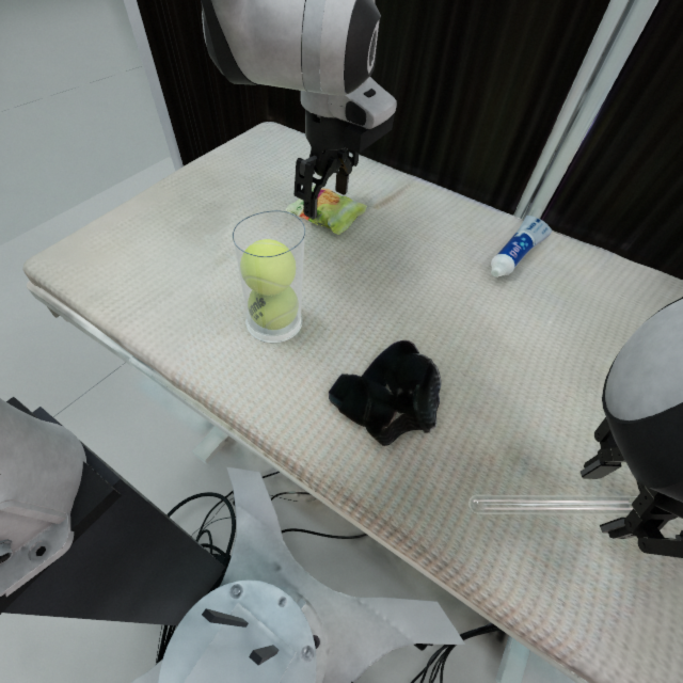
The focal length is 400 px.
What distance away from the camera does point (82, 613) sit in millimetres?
492

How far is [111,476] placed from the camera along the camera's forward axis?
417mm

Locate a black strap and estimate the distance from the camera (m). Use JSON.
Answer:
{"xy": [398, 366], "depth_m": 0.486}

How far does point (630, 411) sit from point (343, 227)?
556 millimetres

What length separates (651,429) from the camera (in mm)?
158

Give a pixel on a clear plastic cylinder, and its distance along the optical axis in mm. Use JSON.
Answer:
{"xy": [267, 298], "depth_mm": 461}

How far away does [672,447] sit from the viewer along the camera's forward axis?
15.1cm

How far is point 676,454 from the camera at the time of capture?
150mm

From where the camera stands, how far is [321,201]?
0.695m

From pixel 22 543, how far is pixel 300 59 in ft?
1.726

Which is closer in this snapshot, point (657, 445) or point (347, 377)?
point (657, 445)

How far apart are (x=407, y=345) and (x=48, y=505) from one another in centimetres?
40.2

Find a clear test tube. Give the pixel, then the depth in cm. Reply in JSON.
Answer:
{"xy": [546, 508], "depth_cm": 41.0}

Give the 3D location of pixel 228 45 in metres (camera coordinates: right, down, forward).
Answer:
(-0.114, -0.301, 0.405)

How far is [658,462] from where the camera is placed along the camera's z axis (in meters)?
0.158

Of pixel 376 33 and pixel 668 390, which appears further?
pixel 376 33

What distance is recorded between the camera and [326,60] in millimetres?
404

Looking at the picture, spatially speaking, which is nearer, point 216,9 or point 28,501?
point 28,501

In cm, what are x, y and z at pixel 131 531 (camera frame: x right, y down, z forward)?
(-25.9, 23.5, 49.3)

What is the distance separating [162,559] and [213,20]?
704 millimetres
